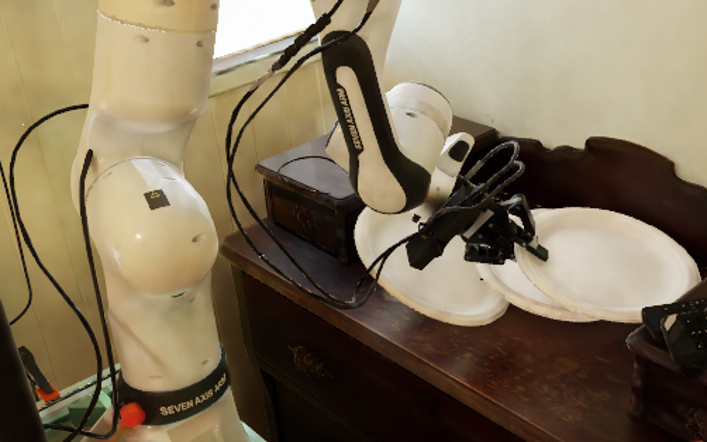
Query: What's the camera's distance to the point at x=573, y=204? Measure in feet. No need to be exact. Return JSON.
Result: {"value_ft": 5}
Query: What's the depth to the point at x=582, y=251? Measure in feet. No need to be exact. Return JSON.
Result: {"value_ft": 4}
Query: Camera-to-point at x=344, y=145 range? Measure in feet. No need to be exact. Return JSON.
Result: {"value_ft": 4}
